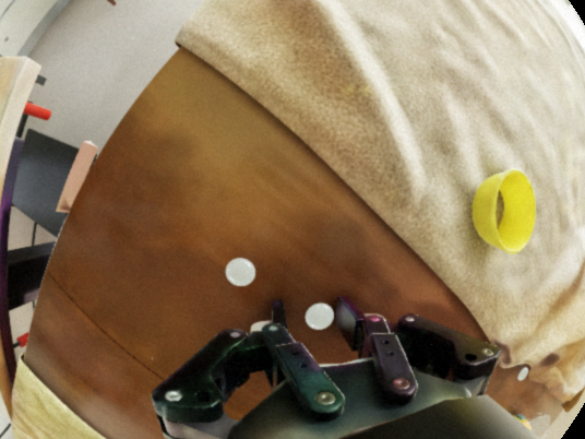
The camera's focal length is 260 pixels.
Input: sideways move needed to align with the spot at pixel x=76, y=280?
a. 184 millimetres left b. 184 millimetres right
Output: a. 184 millimetres left
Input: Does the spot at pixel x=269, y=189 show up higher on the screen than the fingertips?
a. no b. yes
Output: b. yes
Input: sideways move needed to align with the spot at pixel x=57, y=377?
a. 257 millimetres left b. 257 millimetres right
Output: a. 257 millimetres left
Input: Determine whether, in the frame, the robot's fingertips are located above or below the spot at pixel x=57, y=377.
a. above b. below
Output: a. above
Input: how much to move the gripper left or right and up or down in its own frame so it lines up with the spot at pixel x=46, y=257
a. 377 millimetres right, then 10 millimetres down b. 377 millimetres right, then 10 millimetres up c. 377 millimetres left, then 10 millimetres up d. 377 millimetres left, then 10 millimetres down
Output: d. 377 millimetres left, then 10 millimetres down
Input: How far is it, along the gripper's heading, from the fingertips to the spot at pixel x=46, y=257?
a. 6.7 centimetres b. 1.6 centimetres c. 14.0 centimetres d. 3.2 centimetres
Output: c. 14.0 centimetres
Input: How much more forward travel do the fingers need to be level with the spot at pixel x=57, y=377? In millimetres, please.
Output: 7 millimetres.
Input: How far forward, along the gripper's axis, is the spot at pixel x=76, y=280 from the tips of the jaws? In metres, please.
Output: 0.006 metres.
